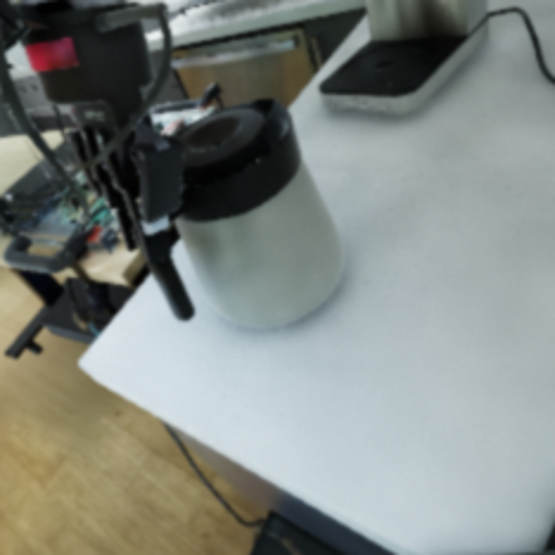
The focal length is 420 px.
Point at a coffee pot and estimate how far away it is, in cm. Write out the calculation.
Position in the image: (231, 243)
Endpoints: (185, 244), (317, 189)
Size in pixels = √((317 - 185)² + (244 - 189)²) = 143 px
Actual size ≈ 12.9 cm
Distance = focal length × actual size / size in pixels = 420 × 12.9 / 143 = 37.9 cm
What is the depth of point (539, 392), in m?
0.297
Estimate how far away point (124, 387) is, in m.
0.432
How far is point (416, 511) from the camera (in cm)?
27.3
